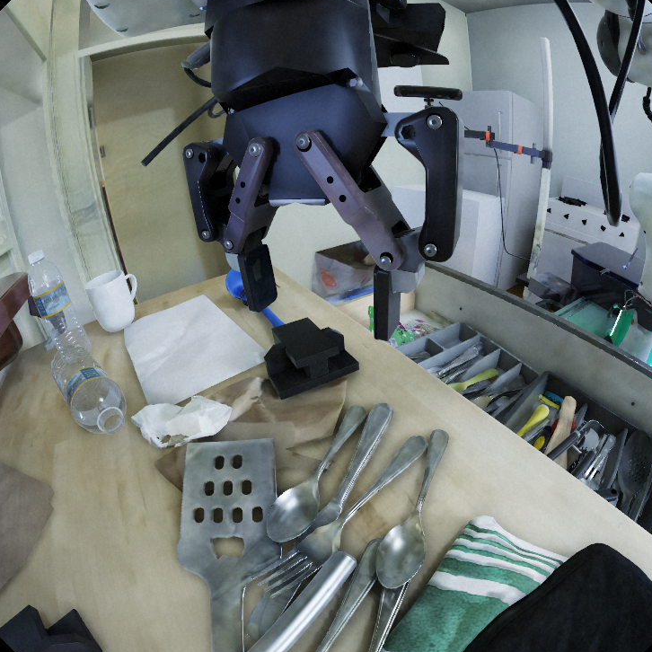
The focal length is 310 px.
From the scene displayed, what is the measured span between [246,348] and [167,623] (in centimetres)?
34.9

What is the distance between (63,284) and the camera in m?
0.379

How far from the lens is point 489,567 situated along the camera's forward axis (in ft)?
0.468

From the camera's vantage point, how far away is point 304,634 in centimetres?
13.8

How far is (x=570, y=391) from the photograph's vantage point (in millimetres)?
479

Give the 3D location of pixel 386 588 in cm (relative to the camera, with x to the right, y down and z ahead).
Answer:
(4.1, 18.0, 15.9)

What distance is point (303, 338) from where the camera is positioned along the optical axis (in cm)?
36.1

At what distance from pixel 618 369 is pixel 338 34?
2.138ft

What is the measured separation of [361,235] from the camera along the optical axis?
0.403ft

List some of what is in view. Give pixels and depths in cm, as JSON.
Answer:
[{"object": "spatula", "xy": [295, 618], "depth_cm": 13.4}, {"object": "spoon", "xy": [291, 505], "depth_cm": 22.9}, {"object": "slotted server", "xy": [220, 577], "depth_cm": 17.1}, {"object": "green striped towel", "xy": [501, 574], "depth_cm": 13.4}, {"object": "fork", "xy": [319, 555], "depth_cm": 18.8}]

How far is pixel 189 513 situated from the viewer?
214 millimetres

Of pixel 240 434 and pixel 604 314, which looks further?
pixel 604 314

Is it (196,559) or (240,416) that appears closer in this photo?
(196,559)

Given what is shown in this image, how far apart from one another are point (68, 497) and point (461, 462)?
0.400m

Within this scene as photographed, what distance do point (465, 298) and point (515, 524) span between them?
586 mm

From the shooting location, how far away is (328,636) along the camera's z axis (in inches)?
5.02

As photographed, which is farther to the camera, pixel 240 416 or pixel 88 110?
pixel 88 110

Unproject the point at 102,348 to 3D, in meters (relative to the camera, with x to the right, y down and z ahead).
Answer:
(-0.392, 0.041, 0.453)
